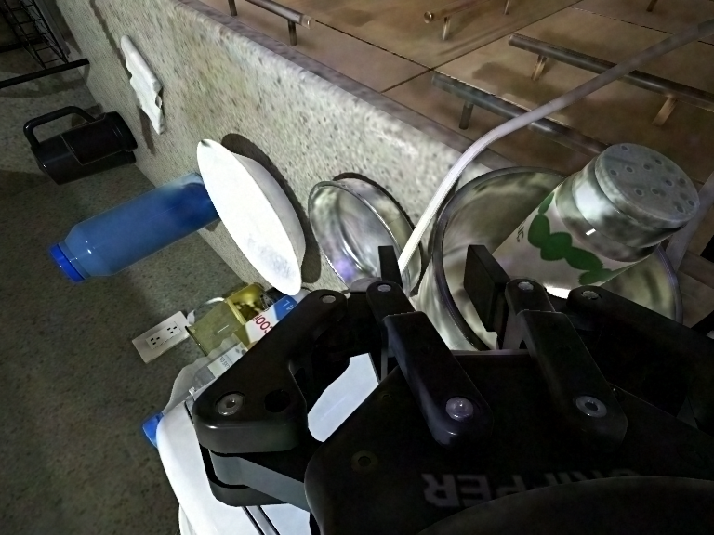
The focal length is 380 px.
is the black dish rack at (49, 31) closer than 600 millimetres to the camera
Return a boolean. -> False
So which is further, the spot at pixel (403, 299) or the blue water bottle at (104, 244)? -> The blue water bottle at (104, 244).
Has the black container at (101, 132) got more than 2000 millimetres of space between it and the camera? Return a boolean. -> False
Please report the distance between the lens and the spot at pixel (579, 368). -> 82 millimetres.
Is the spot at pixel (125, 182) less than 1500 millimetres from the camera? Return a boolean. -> True
